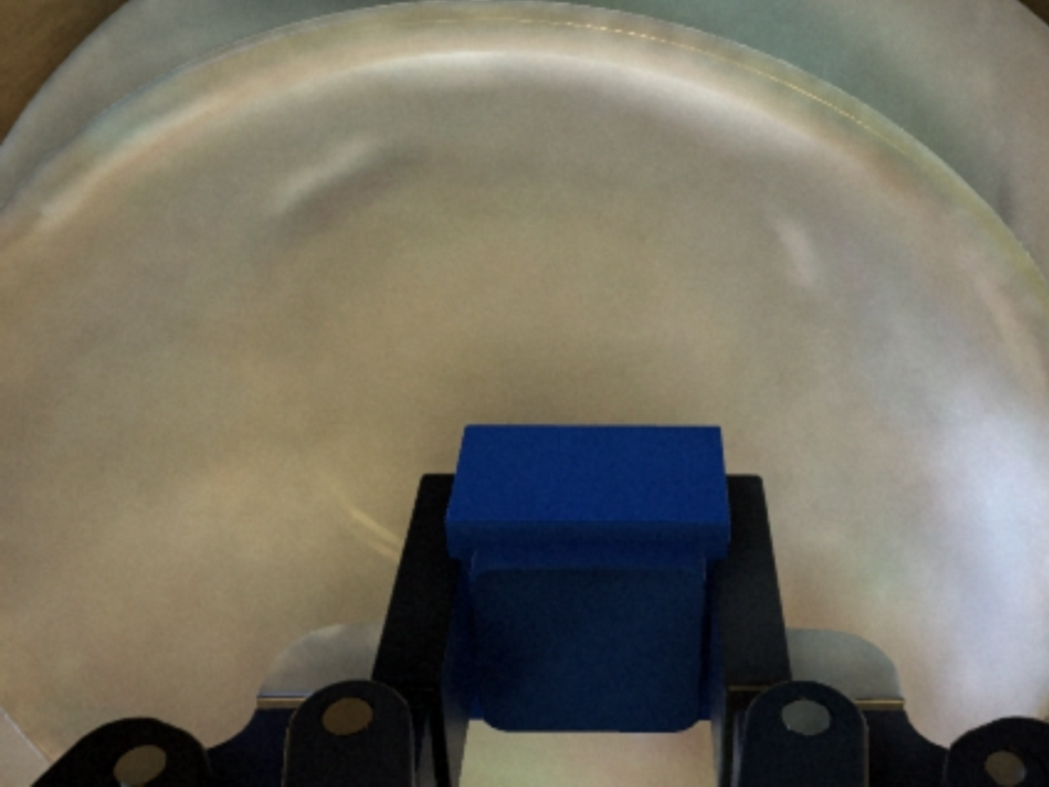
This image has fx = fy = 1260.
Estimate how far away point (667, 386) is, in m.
0.184
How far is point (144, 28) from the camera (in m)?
0.138
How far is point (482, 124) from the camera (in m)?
0.156
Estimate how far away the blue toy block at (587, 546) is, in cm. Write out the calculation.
True span ≈ 3.7 cm
Edge pixels: (587, 424), (587, 732)
Span in the image = 732 − 424 = 308 px
Depth = focal length × true span / span in the image = 1260 × 3.7 / 308 = 15.1 cm
